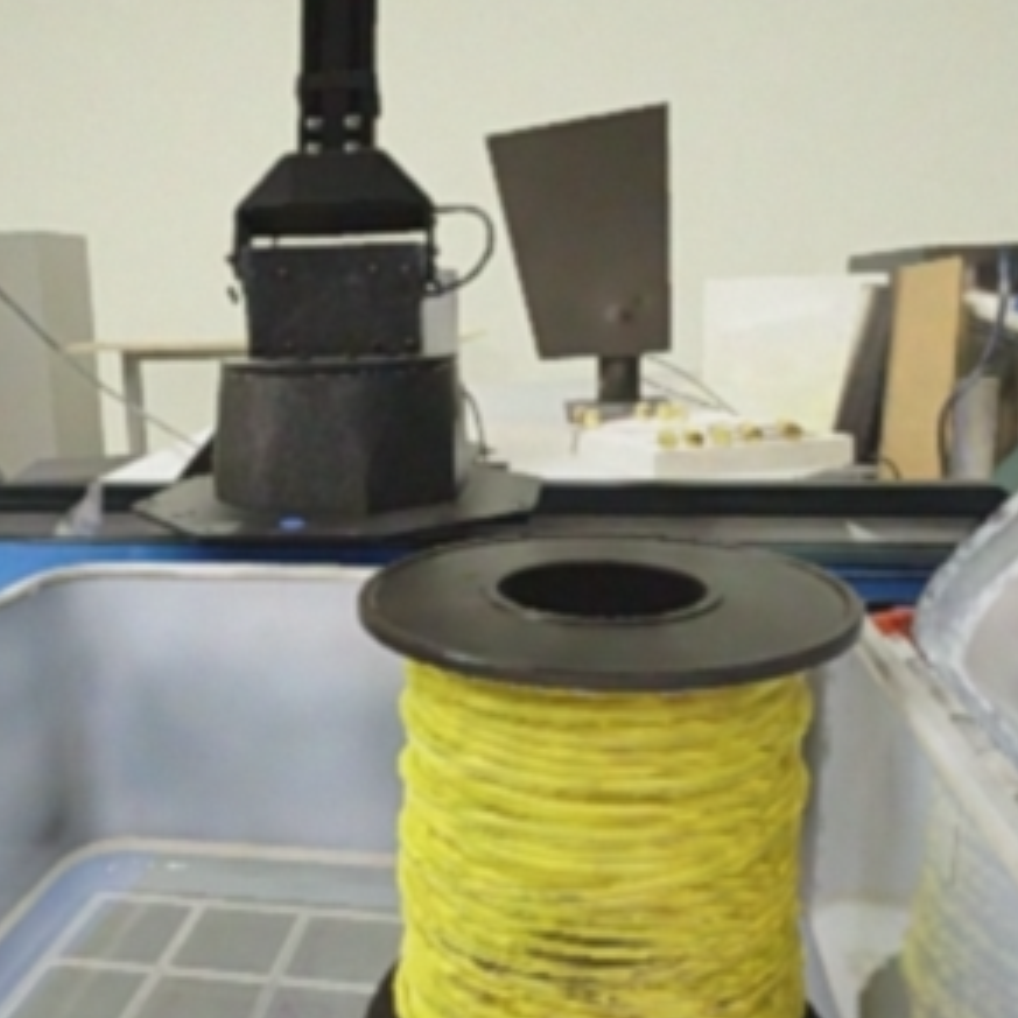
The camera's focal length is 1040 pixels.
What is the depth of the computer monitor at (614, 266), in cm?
127.9
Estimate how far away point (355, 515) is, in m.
0.488
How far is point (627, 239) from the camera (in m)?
1.293
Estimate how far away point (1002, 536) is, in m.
0.209
